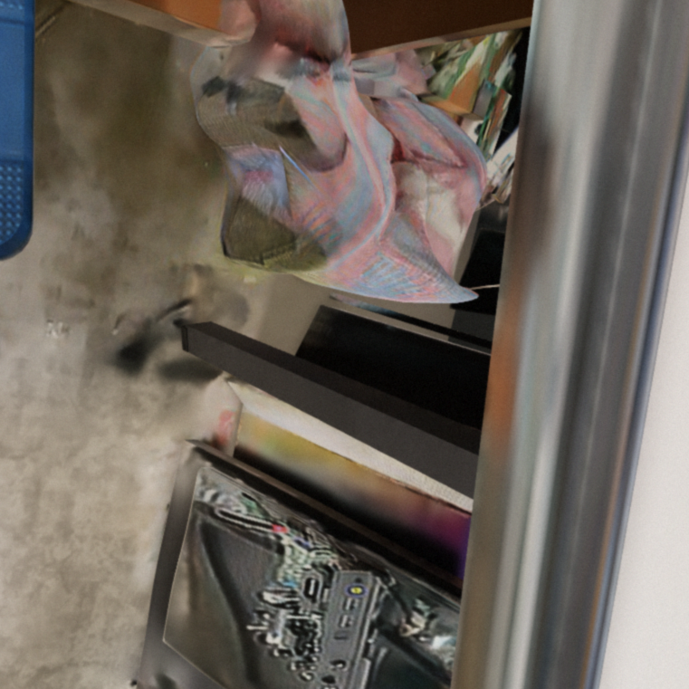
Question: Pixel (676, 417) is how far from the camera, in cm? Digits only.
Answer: 9.7

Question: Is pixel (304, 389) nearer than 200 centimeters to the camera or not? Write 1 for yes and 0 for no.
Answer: 1

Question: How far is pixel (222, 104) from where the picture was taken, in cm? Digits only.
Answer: 119.0

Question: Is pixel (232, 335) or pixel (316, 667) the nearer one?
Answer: pixel (316, 667)

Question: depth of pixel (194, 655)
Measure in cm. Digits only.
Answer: 118.5

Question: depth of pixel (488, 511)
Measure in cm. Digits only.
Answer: 9.7

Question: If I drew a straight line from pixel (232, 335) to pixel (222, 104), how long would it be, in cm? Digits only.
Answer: 31.3

